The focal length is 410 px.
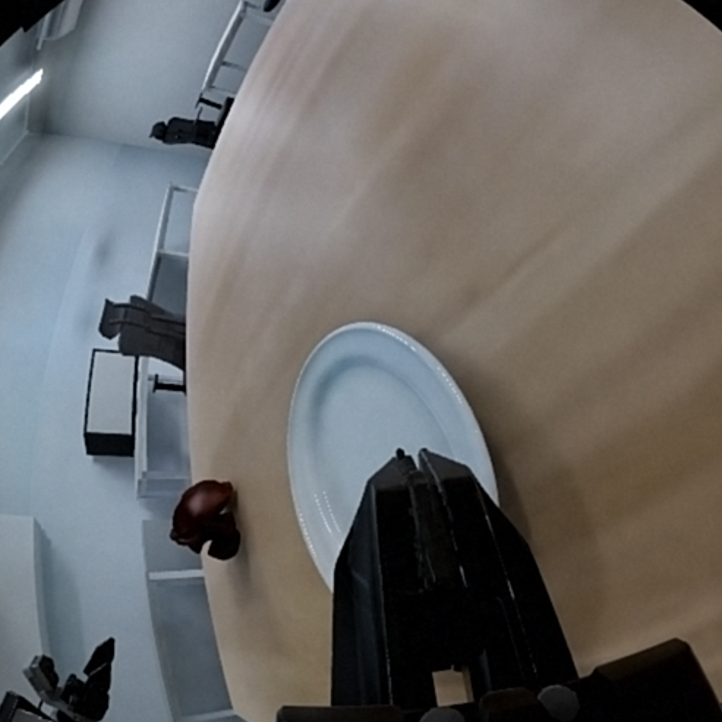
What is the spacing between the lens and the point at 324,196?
0.298 m

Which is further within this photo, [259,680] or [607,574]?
[259,680]

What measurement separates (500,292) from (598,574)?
0.355ft

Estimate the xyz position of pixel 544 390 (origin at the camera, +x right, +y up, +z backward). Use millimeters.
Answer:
(63, -9, -130)

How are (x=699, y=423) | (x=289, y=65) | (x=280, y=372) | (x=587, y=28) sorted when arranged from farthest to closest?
1. (x=289, y=65)
2. (x=280, y=372)
3. (x=587, y=28)
4. (x=699, y=423)

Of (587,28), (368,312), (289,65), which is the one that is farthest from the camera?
(289,65)

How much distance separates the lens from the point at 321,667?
0.747 ft

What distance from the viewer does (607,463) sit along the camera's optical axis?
0.348 feet

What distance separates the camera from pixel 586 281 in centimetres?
12.0

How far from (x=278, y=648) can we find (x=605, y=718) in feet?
1.195

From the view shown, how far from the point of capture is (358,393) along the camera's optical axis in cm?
21.5

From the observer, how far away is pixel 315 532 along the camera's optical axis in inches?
8.09

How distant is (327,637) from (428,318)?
0.213 meters

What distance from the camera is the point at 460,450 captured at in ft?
0.450

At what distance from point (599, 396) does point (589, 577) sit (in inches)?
2.30

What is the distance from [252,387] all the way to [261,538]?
0.142 meters

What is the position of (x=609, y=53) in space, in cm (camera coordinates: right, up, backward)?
(9.5, 12.5, -10.8)

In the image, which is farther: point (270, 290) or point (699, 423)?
point (270, 290)

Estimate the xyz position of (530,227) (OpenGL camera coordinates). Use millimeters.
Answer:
(64, 52, -141)

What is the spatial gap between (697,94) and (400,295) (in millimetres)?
162

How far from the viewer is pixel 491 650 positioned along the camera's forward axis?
44 mm

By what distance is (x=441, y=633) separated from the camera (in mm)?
54

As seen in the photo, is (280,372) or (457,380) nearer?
(457,380)
